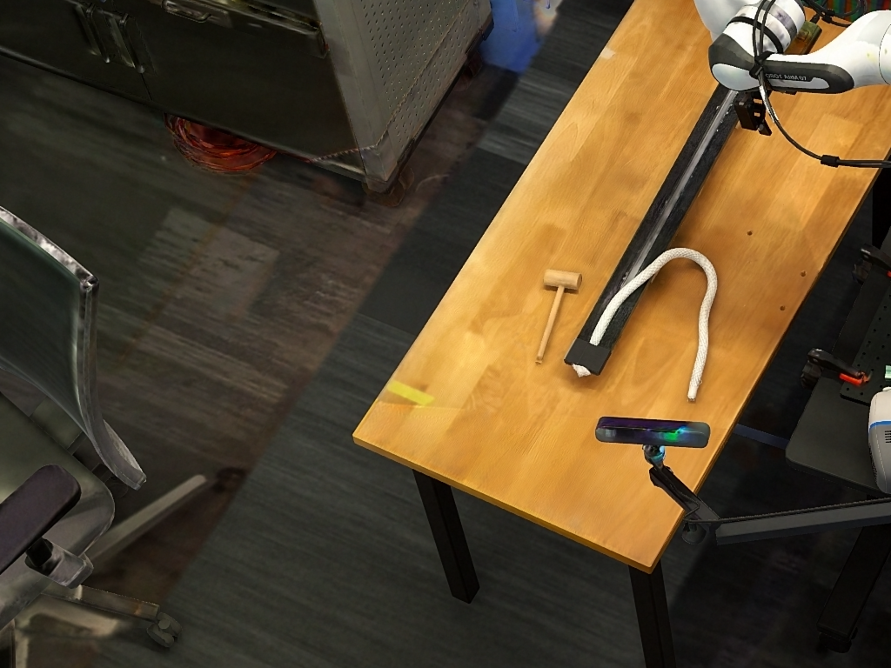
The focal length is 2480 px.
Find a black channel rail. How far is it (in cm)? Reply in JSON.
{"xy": [686, 164], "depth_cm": 456.2}
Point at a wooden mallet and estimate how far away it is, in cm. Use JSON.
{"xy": [559, 281], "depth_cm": 450.3}
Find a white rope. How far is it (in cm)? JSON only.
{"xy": [705, 263], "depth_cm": 448.5}
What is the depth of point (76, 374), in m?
4.465
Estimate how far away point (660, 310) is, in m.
4.474
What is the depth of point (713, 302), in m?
4.467
